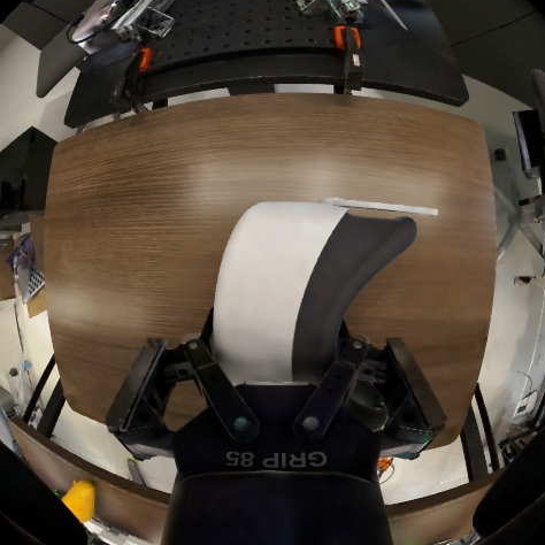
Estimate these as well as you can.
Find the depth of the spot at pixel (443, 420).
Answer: About 74 mm
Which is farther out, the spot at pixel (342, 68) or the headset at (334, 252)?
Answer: The spot at pixel (342, 68)
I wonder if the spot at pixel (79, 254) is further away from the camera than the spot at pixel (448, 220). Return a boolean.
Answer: True
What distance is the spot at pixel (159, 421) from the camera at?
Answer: About 85 mm
